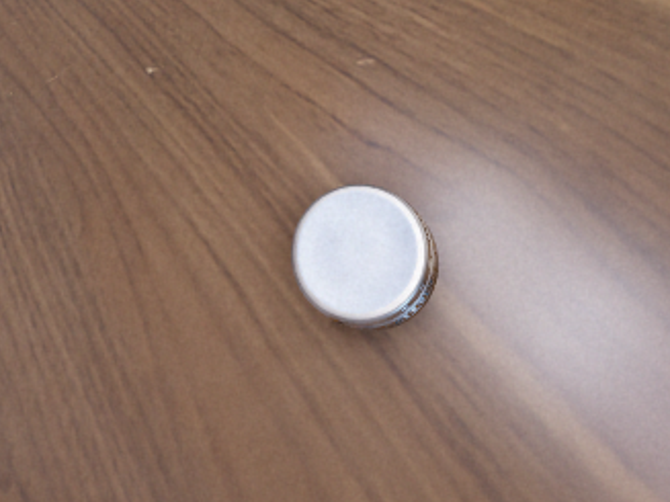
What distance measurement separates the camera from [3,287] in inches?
6.89

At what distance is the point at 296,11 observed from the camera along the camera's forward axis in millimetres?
159

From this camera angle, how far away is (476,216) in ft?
0.428

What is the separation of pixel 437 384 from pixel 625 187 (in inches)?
2.81

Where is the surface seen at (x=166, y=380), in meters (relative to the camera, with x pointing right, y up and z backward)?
(-0.058, -0.040, -0.148)

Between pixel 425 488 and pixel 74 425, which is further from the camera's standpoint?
pixel 74 425

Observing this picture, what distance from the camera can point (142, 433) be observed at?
0.147 m

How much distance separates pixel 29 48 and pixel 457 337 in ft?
0.849

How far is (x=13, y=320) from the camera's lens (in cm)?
17.0

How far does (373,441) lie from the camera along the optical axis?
0.129 m

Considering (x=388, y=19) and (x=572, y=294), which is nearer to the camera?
(x=572, y=294)

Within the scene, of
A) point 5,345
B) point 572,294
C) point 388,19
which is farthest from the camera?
point 5,345

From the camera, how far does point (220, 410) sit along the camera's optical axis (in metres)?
0.141

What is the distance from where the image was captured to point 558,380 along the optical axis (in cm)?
12.1

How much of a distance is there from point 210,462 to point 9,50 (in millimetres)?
245

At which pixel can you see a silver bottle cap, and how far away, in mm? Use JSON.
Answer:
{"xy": [361, 234], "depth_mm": 119}

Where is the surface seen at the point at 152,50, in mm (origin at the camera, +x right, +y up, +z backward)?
(-88, 96, -177)
